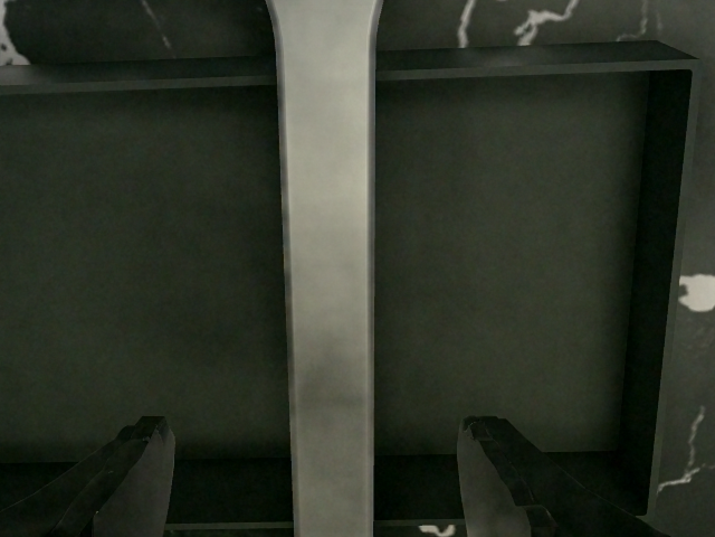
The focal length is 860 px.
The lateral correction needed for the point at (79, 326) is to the left.
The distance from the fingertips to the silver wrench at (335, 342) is 2.4 centimeters.
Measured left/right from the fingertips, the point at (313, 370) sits 0.3 centimeters to the left.
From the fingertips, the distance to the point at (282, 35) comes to 6.1 centimeters.
